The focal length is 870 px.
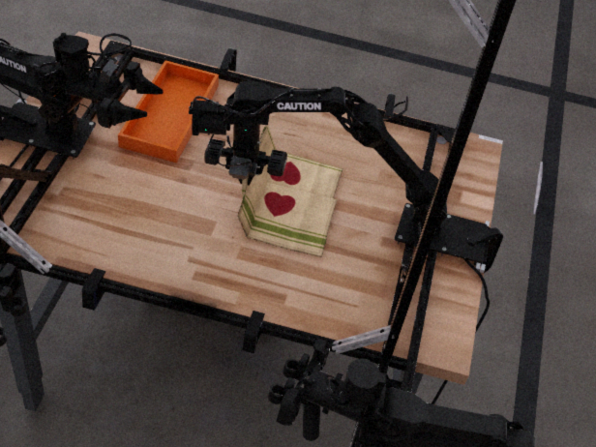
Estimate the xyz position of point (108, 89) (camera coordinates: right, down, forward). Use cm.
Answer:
(-42.3, -30.1, 196.8)

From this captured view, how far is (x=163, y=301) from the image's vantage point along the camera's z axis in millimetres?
1913

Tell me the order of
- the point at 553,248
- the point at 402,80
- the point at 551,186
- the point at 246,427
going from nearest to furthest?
the point at 246,427 < the point at 553,248 < the point at 551,186 < the point at 402,80

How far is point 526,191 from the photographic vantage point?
342.2 centimetres

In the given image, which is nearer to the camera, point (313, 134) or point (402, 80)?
point (313, 134)

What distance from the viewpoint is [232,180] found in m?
2.163

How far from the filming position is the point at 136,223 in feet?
6.712

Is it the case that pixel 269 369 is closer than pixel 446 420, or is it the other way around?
pixel 446 420

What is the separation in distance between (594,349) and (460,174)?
107.3 centimetres

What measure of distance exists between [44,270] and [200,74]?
0.717 metres

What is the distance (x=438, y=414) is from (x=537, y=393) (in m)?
1.403

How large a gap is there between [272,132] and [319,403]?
92.5 cm

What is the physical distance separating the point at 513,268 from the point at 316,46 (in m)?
1.386

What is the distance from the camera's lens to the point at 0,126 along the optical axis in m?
2.168

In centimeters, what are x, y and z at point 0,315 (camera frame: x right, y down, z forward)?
(-74.8, 23.1, 226.0)

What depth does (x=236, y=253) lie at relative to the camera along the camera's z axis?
2016 millimetres

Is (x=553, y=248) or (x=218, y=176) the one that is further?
(x=553, y=248)

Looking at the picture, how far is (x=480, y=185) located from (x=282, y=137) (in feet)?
1.737

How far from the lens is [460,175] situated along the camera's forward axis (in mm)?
2254

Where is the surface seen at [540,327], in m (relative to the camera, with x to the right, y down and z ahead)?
(0.835, 0.358, 2.997)

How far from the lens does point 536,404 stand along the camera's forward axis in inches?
110.16

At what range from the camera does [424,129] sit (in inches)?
92.36

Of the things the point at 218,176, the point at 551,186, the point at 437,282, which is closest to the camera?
the point at 437,282
